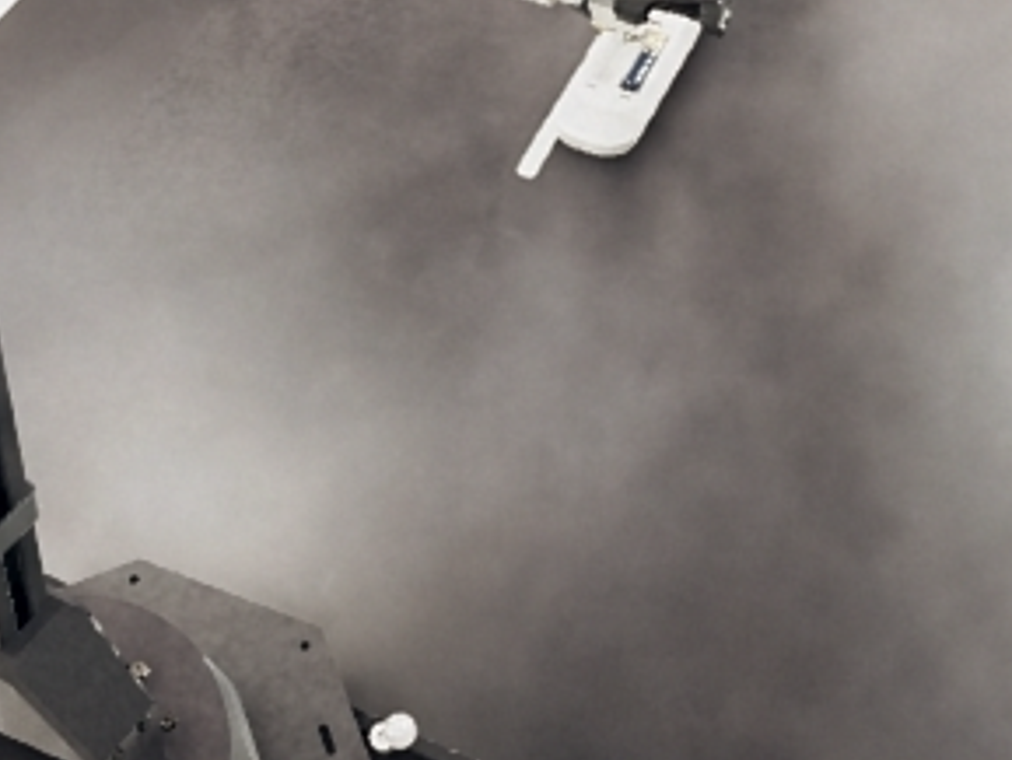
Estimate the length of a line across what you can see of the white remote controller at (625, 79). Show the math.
Actual span: about 4.6 cm
Edge pixels: (588, 57), (658, 98)
Span in the image = sqrt((658 - 588)^2 + (98 - 57)^2) = 81 px
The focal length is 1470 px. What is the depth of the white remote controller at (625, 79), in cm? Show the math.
Depth = focal length * actual span / span in the image = 1470 * 4.6 / 81 = 83.5 cm
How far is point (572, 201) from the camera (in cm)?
77.7
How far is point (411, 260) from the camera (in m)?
0.75
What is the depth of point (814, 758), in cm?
59.9
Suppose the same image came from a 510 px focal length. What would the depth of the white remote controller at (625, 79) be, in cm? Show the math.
Depth = focal length * actual span / span in the image = 510 * 4.6 / 81 = 29.0 cm
